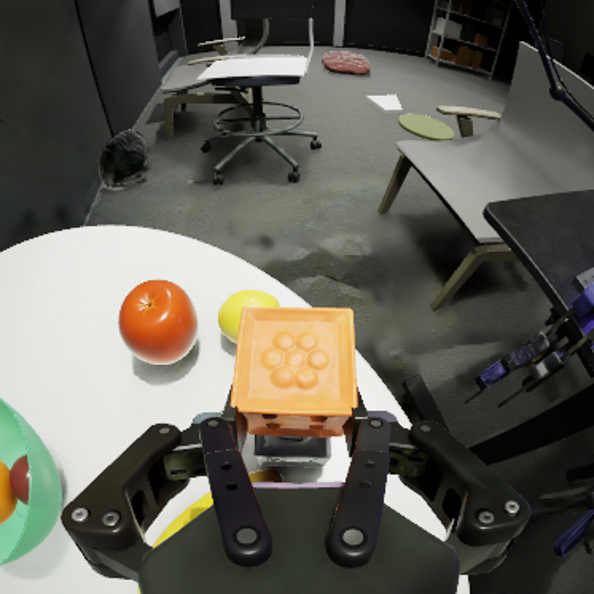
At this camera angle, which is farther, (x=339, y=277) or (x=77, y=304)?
(x=339, y=277)

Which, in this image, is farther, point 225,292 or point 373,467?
point 225,292

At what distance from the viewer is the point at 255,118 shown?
164.2 centimetres

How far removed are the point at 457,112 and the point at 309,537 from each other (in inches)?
62.48

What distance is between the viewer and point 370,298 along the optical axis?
127.9cm

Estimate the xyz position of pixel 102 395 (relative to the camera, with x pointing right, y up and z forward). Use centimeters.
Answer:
(-19.6, -9.6, 28.4)

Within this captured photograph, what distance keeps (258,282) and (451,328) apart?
3.509 feet

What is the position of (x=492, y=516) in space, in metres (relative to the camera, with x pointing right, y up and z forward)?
(0.055, -0.059, 0.067)

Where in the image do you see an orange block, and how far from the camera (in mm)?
(298, 347), 151 mm

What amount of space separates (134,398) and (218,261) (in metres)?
0.183

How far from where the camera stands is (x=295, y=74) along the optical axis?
1.288 meters

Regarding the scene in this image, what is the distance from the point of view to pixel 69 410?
273mm

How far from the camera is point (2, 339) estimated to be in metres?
0.317

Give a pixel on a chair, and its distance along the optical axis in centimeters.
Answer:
(257, 94), 153.8 centimeters

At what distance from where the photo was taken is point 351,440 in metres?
0.129

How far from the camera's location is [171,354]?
0.268m

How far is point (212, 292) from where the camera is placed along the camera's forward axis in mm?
359

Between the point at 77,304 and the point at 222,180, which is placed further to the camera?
the point at 222,180

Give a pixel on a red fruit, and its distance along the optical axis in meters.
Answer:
[171, 333], 0.259 meters

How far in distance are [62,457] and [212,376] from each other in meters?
0.180
